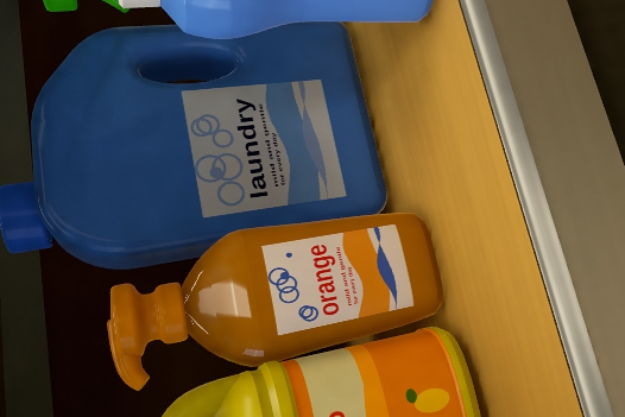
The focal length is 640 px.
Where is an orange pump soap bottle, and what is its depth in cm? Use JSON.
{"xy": [242, 317], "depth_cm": 38.9}
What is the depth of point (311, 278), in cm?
40.7
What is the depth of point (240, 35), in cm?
36.1
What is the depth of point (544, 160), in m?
0.34
